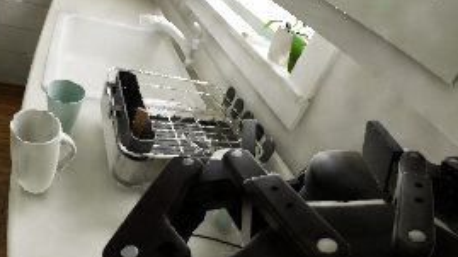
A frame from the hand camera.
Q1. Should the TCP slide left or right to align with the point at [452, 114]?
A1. right

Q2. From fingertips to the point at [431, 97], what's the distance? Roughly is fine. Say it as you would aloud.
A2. fourteen centimetres

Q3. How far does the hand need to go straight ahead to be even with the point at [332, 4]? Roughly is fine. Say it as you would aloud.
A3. twenty centimetres

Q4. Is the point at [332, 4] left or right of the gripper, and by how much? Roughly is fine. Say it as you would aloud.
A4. right: six centimetres

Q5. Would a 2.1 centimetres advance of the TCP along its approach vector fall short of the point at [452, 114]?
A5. yes

